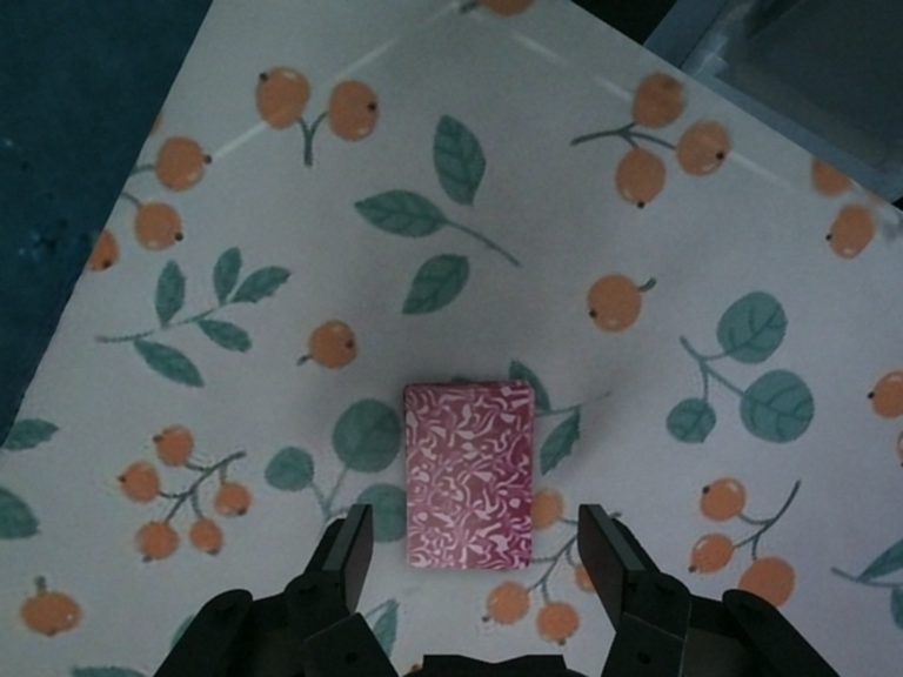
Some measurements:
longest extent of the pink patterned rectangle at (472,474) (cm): 8.7
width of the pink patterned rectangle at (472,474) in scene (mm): 57
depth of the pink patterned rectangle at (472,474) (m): 0.173
